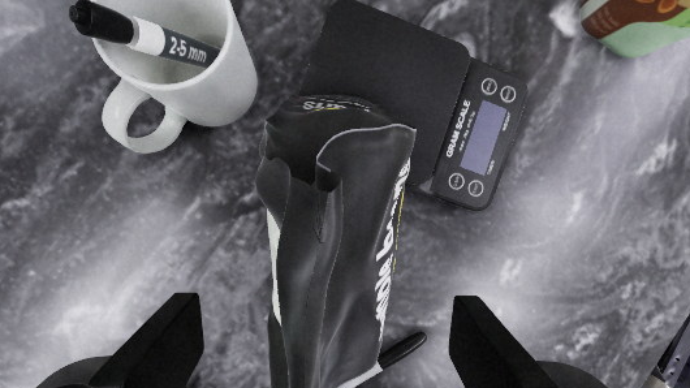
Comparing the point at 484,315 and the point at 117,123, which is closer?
the point at 484,315

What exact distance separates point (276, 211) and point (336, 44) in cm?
21.8

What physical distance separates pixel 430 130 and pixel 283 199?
0.216m

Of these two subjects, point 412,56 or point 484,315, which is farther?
point 412,56

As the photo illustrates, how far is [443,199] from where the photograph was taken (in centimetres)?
28.4

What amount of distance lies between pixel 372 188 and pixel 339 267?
0.032 metres

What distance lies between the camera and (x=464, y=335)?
8.9cm

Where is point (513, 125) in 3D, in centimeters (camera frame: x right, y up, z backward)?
(15.2, 6.2, -29.2)

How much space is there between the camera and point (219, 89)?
0.671 feet

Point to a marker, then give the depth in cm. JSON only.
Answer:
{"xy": [164, 47], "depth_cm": 19.6}

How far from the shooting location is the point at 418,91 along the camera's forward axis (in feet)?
0.876

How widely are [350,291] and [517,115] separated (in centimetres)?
25.0

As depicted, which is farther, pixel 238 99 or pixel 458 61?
pixel 458 61

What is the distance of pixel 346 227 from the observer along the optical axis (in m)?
0.111

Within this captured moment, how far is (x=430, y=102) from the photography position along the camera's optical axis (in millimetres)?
268

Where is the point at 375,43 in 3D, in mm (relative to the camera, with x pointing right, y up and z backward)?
(25, 125, -263)

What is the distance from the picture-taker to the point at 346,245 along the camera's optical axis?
114 mm

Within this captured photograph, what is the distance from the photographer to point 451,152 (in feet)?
0.933

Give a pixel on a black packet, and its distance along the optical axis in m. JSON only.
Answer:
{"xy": [335, 253], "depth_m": 0.057}
